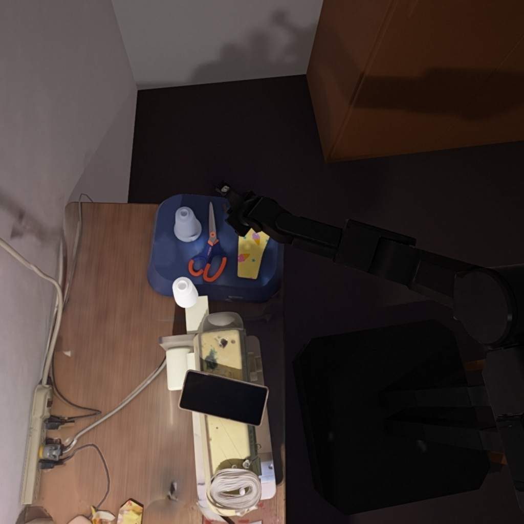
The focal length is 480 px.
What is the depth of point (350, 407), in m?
1.724
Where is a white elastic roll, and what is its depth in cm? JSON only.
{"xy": [232, 484], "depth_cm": 90.3}
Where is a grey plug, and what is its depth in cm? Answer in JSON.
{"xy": [51, 449], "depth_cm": 114.3}
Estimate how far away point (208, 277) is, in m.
1.244
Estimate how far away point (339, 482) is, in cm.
165.0
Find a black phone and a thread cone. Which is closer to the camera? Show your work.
Black phone: at (215, 395), depth ≈ 95.1 cm
Thread cone: at (187, 226), depth ≈ 119.4 cm
Depths: 95.1 < 119.4
Closer to the camera: black phone
